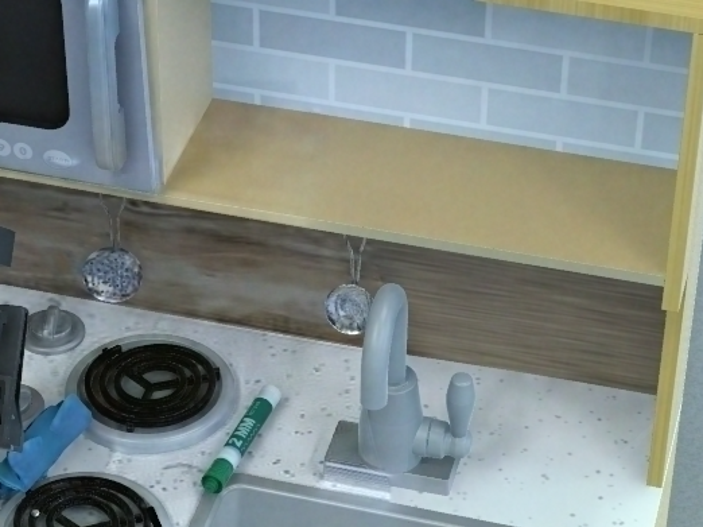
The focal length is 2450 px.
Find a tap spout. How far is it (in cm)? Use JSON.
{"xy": [385, 324], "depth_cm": 170.5}
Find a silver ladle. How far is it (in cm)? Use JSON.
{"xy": [344, 298], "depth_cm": 189.5}
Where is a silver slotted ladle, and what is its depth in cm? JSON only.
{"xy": [119, 291], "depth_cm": 193.7}
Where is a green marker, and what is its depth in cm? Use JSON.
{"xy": [237, 449], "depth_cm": 184.8}
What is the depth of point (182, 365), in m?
1.930
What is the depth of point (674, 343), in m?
1.766
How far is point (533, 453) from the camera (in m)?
1.881
